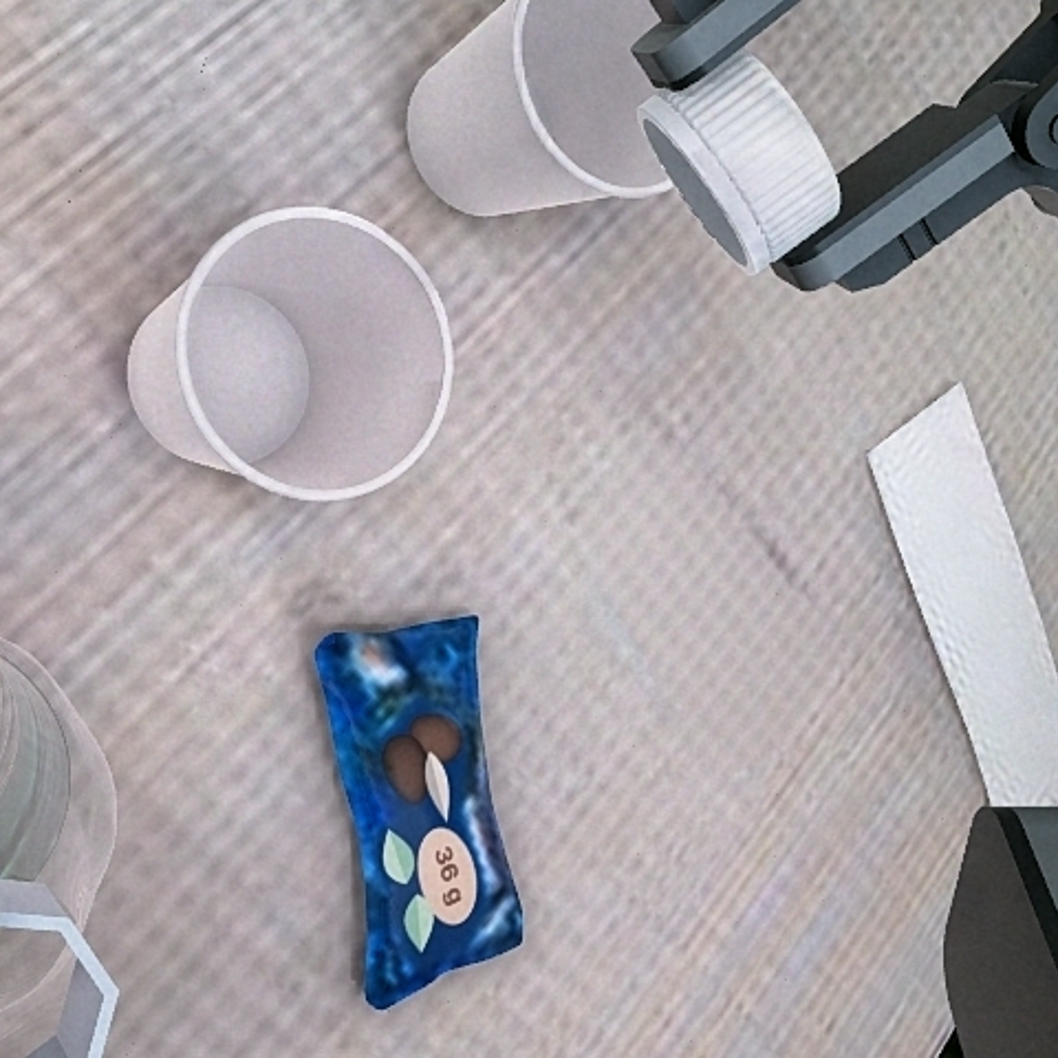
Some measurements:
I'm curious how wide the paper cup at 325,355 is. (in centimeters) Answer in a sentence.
To fit around the paper cup at 325,355, the fingers should spread 6.7 centimetres.

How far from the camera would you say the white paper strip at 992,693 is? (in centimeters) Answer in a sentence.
In this image, the depth of the white paper strip at 992,693 is roughly 54.5 centimetres.

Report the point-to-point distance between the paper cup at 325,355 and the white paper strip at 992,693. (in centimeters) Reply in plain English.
Straight-line distance, the paper cup at 325,355 to the white paper strip at 992,693: 34.1 centimetres.

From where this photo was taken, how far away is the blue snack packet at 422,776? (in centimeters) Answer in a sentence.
Measured from the camera, the blue snack packet at 422,776 is 37.8 centimetres away.

